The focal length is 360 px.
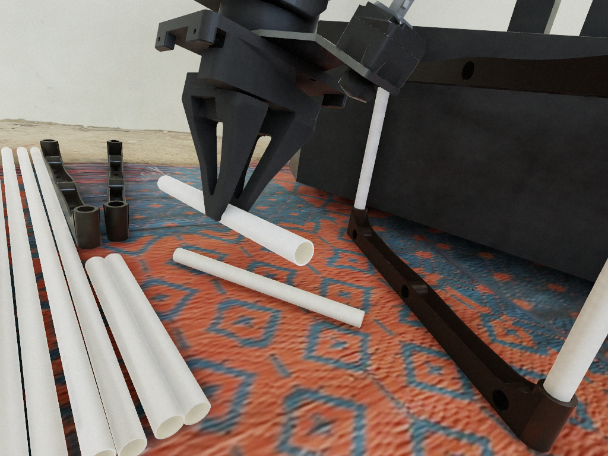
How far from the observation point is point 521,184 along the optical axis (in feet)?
1.204

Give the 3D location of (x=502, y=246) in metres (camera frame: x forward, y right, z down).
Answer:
(0.391, 0.214, 0.020)

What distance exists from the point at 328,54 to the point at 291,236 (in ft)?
0.301

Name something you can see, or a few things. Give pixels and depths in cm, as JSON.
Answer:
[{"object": "long white rod", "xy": [84, 418], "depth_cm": 17.2}, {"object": "short white rod", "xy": [287, 242], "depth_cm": 17.8}]

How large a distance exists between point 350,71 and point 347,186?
32.9cm

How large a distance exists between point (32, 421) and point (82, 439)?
1.05 inches

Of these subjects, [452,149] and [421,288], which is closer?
[421,288]

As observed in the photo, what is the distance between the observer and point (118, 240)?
0.353m

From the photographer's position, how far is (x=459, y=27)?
3.692 feet

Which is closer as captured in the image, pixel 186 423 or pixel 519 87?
pixel 186 423

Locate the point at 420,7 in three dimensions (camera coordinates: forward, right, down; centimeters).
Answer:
(104.2, 33.5, -63.4)

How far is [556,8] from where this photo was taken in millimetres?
549

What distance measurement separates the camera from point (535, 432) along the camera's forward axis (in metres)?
0.202

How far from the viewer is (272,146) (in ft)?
0.707

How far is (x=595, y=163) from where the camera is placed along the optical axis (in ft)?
1.079

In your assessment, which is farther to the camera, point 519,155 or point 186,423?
point 519,155

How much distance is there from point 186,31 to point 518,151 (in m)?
0.327

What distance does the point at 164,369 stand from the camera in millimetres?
206
